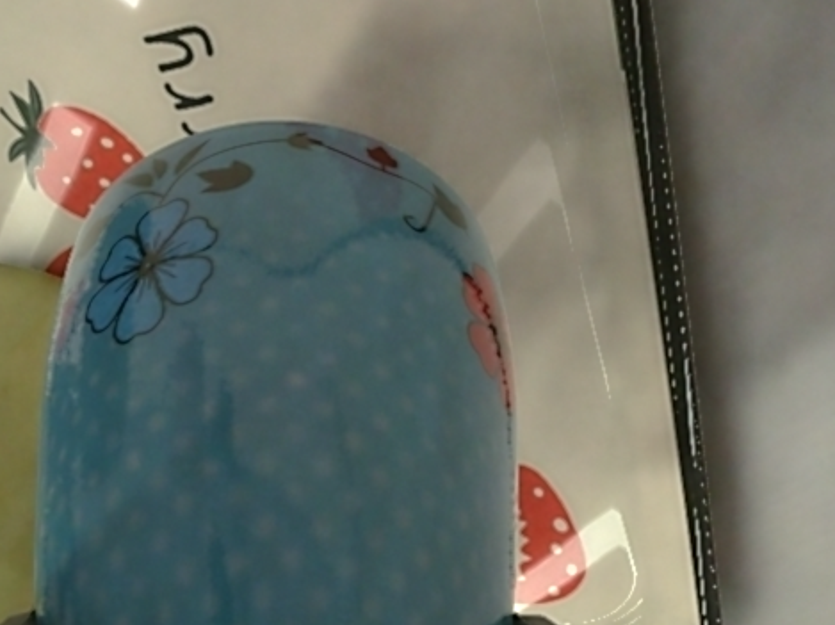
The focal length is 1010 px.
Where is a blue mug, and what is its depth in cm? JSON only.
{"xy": [235, 538], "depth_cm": 12.0}
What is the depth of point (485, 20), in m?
0.205
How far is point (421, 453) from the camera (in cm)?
13.2
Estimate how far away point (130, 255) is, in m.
0.153
